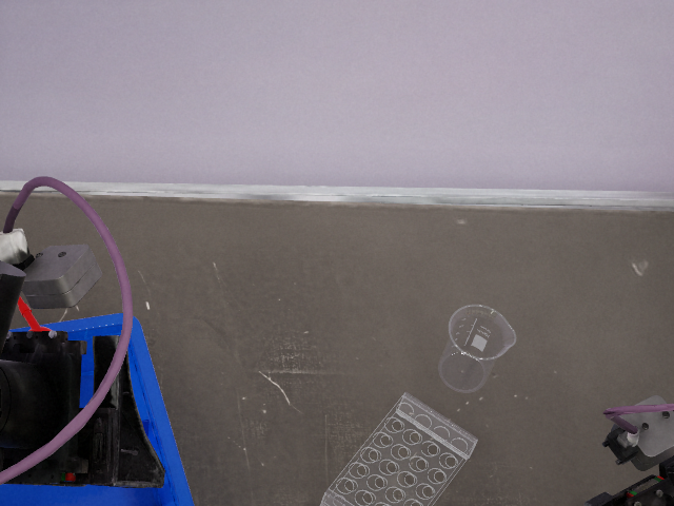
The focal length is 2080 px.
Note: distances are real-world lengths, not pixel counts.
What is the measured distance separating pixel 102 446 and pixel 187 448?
40.1cm

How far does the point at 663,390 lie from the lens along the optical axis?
189.8 cm

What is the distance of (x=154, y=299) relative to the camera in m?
1.851

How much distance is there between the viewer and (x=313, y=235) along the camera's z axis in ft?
6.313

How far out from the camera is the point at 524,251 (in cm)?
196.0

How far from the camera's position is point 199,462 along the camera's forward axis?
1.765m

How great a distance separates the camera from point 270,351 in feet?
6.044

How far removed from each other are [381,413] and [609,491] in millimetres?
211

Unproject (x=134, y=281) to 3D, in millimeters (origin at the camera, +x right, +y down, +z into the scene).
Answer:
(-181, 26, 1858)

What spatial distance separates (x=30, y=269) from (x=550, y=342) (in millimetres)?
650

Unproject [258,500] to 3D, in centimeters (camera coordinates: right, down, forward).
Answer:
(-6.6, 20.8, 175.5)

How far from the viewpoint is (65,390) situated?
1369 mm

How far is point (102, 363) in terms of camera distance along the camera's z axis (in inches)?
54.46

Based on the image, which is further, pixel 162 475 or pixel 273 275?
pixel 273 275

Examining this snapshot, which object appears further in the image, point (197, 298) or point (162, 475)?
point (197, 298)

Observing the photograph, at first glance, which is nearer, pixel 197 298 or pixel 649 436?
pixel 649 436

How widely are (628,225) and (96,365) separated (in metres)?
0.763
